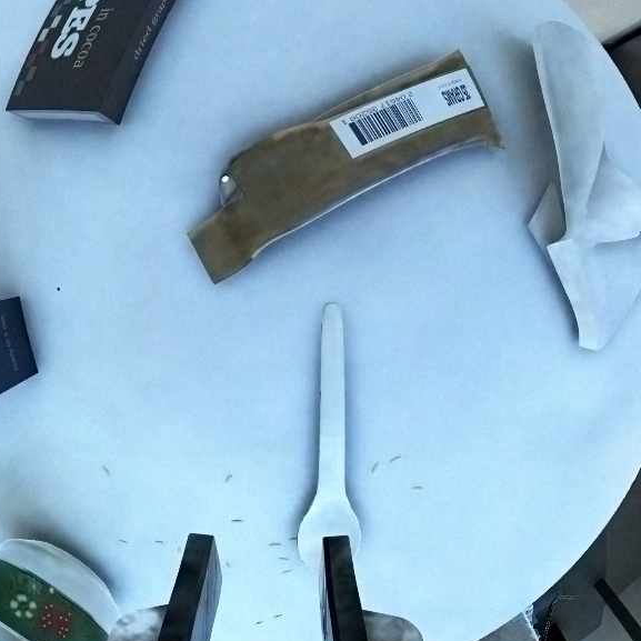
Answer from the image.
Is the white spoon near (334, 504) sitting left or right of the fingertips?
Right, as far as I can tell.
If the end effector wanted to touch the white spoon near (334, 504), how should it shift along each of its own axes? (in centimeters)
The hand-frame displacement from the fingertips to the white spoon near (334, 504) is 3.0 cm right, 4.2 cm down and 7.2 cm forward.
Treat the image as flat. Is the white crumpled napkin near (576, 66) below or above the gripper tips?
The white crumpled napkin near (576, 66) appears above the gripper tips in the image.
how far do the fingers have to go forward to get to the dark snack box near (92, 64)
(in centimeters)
Close to 5.4 cm.
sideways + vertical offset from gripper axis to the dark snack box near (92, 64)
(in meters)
The gripper should go 0.078 m left and 0.168 m up.
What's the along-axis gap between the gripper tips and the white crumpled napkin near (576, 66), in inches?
Estimated 1.2 in.
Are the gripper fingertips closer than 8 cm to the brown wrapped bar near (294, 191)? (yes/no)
No
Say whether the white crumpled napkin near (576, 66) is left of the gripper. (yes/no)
No
